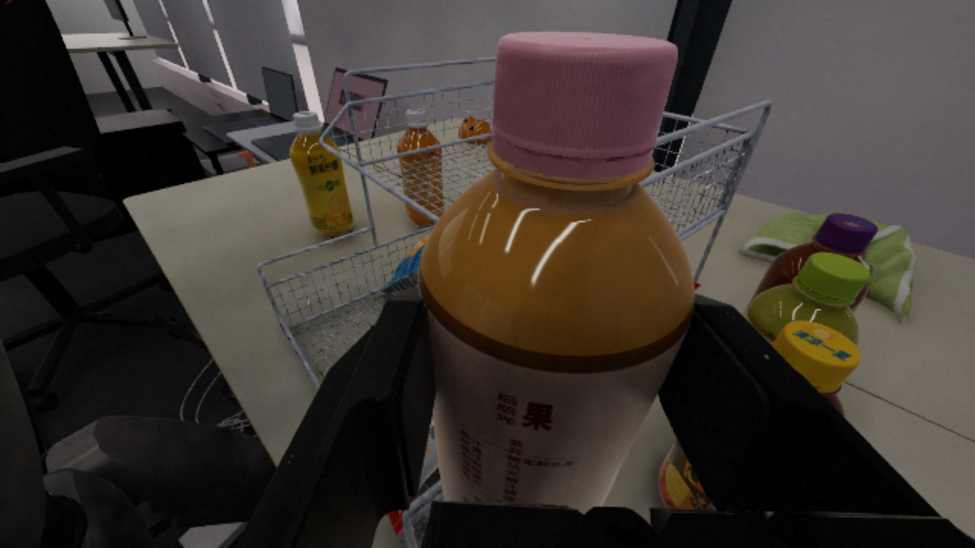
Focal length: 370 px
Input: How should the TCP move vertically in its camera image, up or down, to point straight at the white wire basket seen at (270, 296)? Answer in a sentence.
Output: In my own camera frame, to point at the white wire basket seen at (270, 296) I have to go down.
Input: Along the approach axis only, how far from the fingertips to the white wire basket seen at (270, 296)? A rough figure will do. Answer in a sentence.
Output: Counting only the direction the gripper points, the white wire basket seen at (270, 296) is ahead of the jaw tips by 21 cm.
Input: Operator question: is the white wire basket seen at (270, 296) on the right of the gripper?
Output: nope
